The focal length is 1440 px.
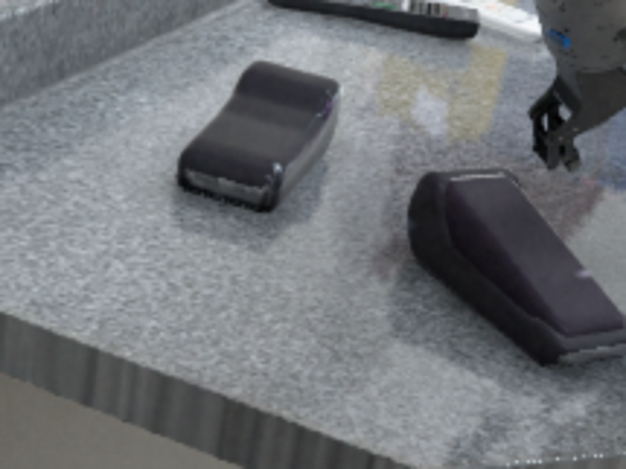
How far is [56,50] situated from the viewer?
112.4 centimetres

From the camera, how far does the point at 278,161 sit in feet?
3.217

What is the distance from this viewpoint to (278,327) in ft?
2.752

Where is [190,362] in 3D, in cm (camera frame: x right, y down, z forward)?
(-6.7, 7.0, 78.6)

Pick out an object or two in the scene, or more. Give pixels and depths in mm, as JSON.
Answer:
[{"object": "glossy black block", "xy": [461, 240], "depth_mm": 911}, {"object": "black remote control", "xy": [458, 18], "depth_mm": 1407}]

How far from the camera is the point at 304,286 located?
892 mm

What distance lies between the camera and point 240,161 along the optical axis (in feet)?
3.198

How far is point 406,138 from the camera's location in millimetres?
1159

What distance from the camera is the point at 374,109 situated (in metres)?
1.208

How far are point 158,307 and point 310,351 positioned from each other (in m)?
0.093

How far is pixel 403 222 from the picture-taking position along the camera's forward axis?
3.303 ft

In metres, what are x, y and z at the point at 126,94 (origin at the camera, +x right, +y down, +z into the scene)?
(-0.146, -0.109, 1.139)

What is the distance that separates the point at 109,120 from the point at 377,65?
0.320 m
